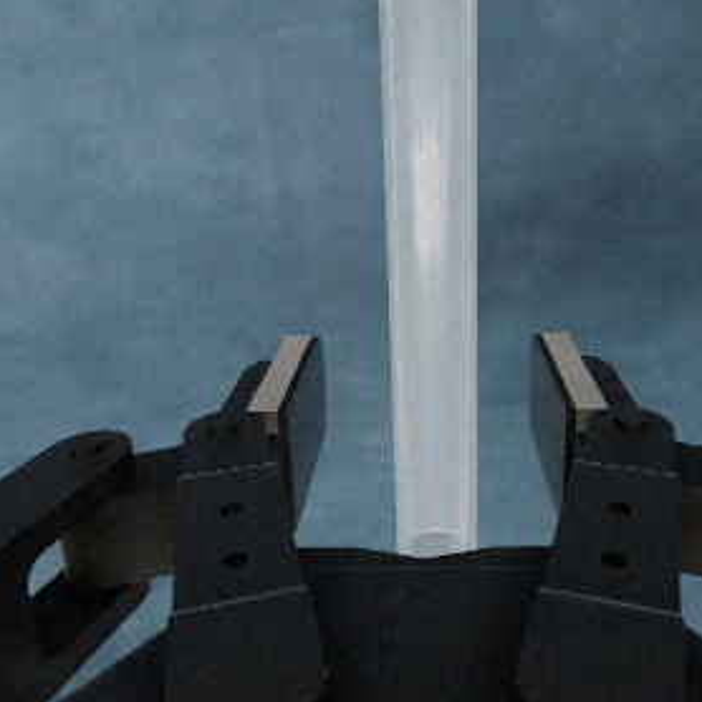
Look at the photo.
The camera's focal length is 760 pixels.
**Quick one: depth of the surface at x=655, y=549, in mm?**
75 mm

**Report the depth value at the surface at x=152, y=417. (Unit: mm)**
212 mm

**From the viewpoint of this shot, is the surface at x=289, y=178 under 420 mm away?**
yes

